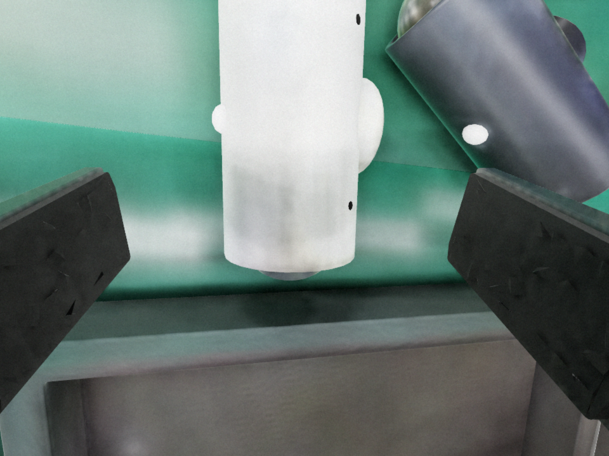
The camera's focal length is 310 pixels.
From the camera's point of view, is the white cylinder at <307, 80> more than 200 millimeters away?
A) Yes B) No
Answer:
B
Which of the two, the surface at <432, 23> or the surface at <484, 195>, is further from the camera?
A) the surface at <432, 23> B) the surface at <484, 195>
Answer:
A
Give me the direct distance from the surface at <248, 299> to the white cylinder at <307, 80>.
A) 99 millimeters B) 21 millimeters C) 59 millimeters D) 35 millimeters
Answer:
A
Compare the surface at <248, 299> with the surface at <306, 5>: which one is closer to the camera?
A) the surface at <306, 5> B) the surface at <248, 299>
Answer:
A
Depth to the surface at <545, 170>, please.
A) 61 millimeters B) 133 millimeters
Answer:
B
